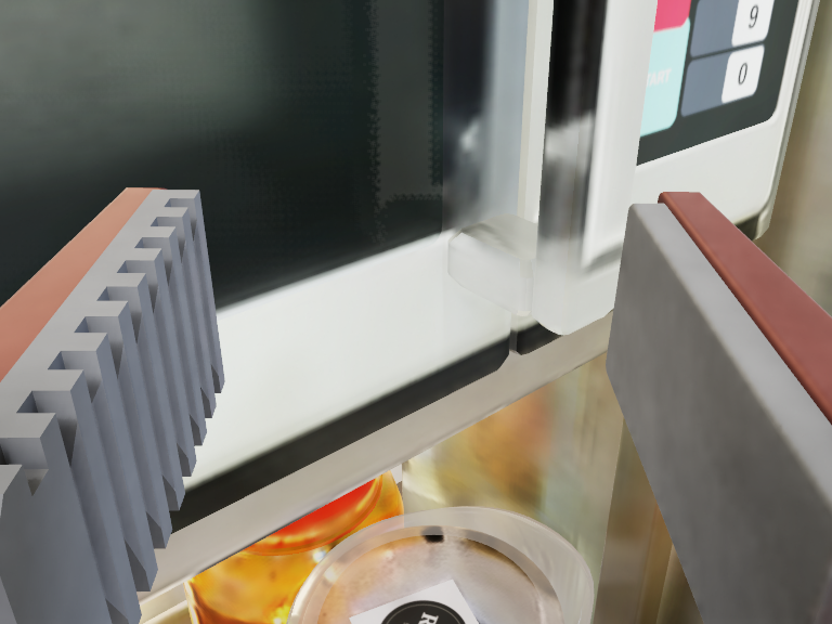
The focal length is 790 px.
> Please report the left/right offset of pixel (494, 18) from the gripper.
1.5 cm right
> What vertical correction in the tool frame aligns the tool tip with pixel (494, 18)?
1.0 cm up
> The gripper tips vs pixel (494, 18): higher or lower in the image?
lower
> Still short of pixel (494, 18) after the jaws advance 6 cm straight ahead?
yes
